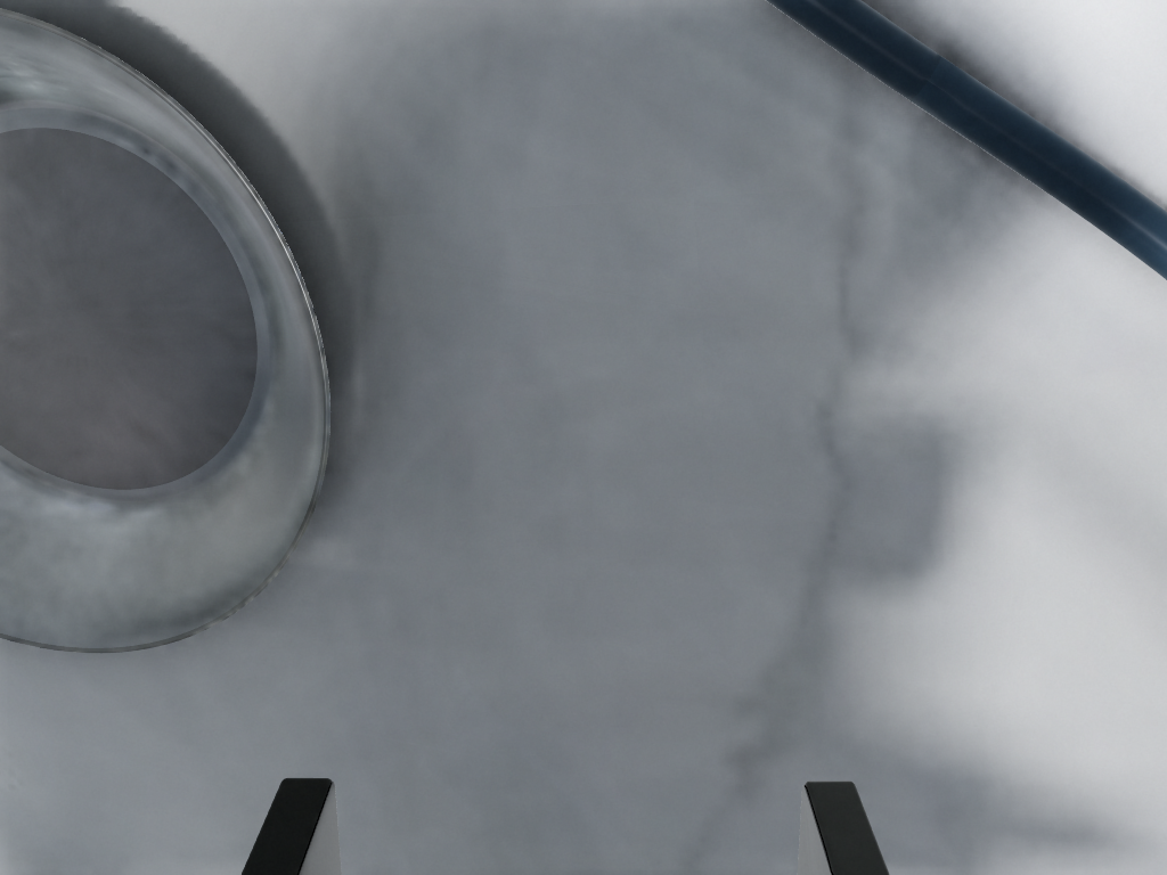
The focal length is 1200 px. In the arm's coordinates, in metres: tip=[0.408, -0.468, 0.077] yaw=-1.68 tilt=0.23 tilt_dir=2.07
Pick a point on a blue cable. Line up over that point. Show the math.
Blue cable: pixel (848, 23)
Spot straight below the gripper: (646, 549)
Gap right in the picture: about 0.031 m
Gap up in the picture: about 0.109 m
Picture right, in the arm's axes = (cos(yaw), sin(yaw)) = (cos(-1.68), sin(-1.68)) = (-0.109, -0.994)
Picture up, in the arm's axes = (-sin(yaw), cos(yaw)) = (0.994, -0.109)
Move = gap right * picture right + gap up * picture up = 0.031 * (-0.109, -0.994) + 0.109 * (0.994, -0.109) = (0.105, -0.043) m
Target = tip + move = (0.408, -0.468) + (0.105, -0.043) = (0.513, -0.511) m
Length of the move = sqrt(0.105^2 + (-0.043)^2) = 0.113 m
Lined up already (within 0.02 m)? 0.113 >= 0.02, so no
